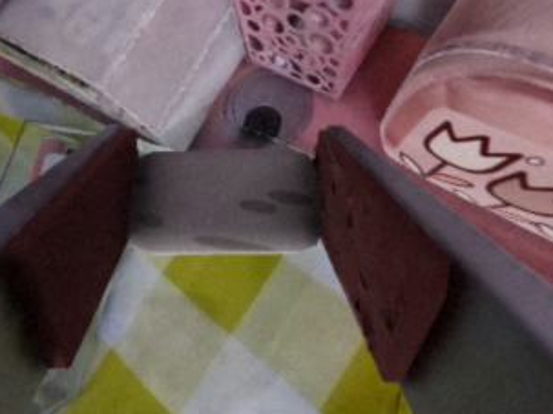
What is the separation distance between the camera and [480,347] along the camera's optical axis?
3.4 cm

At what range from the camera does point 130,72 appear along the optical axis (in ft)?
0.37

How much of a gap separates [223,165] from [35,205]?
39mm

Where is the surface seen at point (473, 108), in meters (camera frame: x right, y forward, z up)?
(0.059, 0.109, 0.033)

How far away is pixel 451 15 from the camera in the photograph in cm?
11.5

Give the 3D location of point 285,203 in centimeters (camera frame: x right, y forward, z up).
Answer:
(0.1, 6.7, 0.2)

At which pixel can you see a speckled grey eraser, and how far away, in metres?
(265, 183), 0.068 metres

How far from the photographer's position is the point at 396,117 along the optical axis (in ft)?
0.47

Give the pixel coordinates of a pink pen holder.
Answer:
(331,13)

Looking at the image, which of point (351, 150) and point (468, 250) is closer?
point (468, 250)

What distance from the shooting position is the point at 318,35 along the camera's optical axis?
0.14 metres

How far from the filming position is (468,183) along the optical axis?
0.494 ft

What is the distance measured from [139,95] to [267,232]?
0.333 feet

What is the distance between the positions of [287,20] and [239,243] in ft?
0.42

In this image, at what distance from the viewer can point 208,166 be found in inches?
2.61

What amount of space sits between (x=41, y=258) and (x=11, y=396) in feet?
0.05

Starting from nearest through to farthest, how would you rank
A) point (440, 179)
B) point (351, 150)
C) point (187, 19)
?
point (351, 150)
point (187, 19)
point (440, 179)

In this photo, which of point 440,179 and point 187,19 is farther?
point 440,179

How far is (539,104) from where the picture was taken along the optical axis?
0.333 feet
